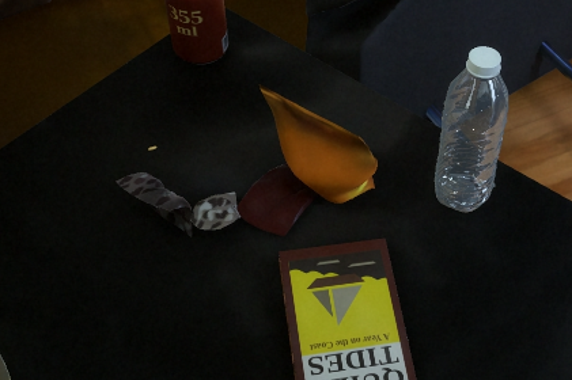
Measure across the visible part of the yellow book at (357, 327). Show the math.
Actual span: about 10.7 cm
Endpoints: (289, 337), (403, 321)
Apparent span = sqrt((403 - 289)^2 + (337 - 321)^2) = 115 px
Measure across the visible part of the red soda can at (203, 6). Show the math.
Actual span: about 6.4 cm
Endpoints: (167, 13), (224, 3)
Apparent span = sqrt((224 - 167)^2 + (13 - 3)^2) = 58 px
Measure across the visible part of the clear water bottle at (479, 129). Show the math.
Actual span: about 6.2 cm
Endpoints: (441, 123), (503, 134)
Apparent span = sqrt((503 - 441)^2 + (134 - 123)^2) = 63 px
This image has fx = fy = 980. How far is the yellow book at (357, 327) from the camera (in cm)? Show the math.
Distance = focal length * actual span / apparent span = 980 * 10.7 / 115 = 91.2 cm
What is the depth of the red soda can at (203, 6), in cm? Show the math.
Distance = focal length * actual span / apparent span = 980 * 6.4 / 58 = 108.1 cm
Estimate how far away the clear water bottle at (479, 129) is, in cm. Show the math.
Distance = focal length * actual span / apparent span = 980 * 6.2 / 63 = 96.4 cm
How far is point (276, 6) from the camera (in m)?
1.88
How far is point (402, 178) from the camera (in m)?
1.06
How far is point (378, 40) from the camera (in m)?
1.39
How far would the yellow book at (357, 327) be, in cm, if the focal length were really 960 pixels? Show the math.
Distance = focal length * actual span / apparent span = 960 * 10.7 / 115 = 89.3 cm
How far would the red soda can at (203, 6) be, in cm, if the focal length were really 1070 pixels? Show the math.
Distance = focal length * actual span / apparent span = 1070 * 6.4 / 58 = 118.1 cm
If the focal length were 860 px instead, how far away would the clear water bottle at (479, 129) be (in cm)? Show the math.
Distance = focal length * actual span / apparent span = 860 * 6.2 / 63 = 84.6 cm
